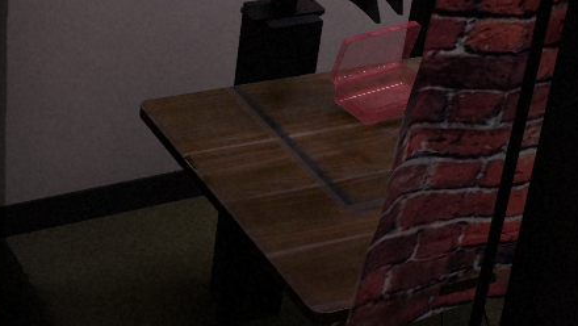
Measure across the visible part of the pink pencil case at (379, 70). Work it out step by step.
Actual span ≈ 18.6 cm
Edges: (369, 31), (391, 118)
Span in the image = √((391 - 369)² + (118 - 31)²) = 90 px
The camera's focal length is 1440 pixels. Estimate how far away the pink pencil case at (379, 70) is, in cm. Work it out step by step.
Depth = focal length · actual span / span in the image = 1440 · 18.6 / 90 = 297.6 cm
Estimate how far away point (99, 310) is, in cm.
372.3
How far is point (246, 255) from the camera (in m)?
2.677
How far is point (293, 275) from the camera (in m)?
2.492
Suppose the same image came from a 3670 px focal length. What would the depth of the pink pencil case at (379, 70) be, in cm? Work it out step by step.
Depth = focal length · actual span / span in the image = 3670 · 18.6 / 90 = 758.5 cm
